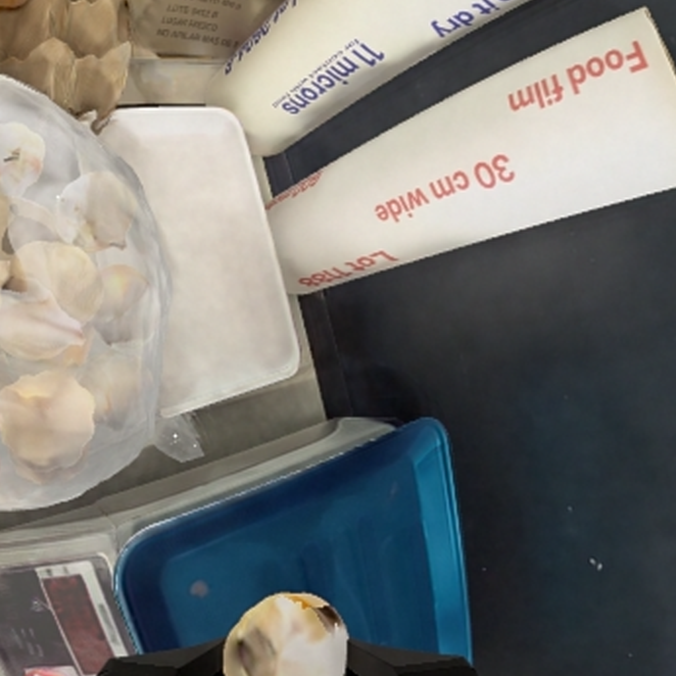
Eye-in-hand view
Compared with the jaws, the white film roll @ (498, 140) is off to the right.
In the wrist camera frame, the gripper points at the white film roll @ (498, 140) by going up.
The forward offset of the white film roll @ (498, 140) from the gripper's fingertips along the tool axis is 1 centimeter.
